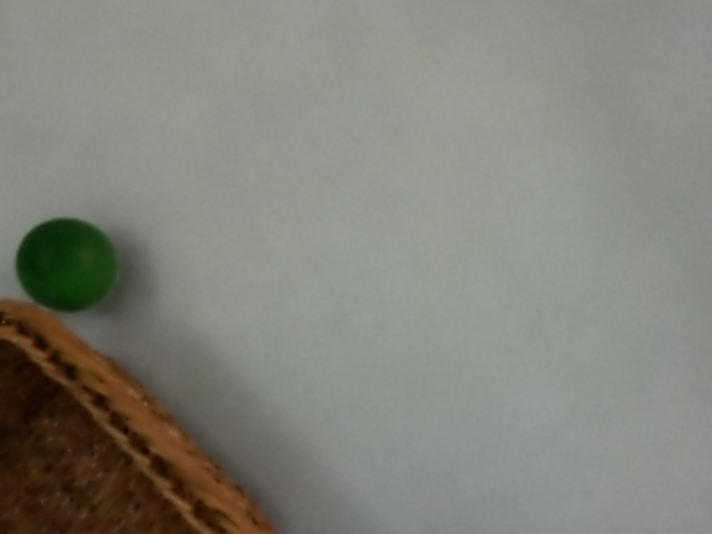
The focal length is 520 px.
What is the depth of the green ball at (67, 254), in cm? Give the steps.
Physical span ≈ 4.3 cm
Edge pixels: (67, 217), (67, 313)
Apparent span = 313 − 217 = 96 px
Depth = focal length × physical span ÷ apparent span = 520 × 4.3 ÷ 96 = 23.3 cm
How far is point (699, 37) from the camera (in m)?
0.207
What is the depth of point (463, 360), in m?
0.229
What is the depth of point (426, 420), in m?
0.233
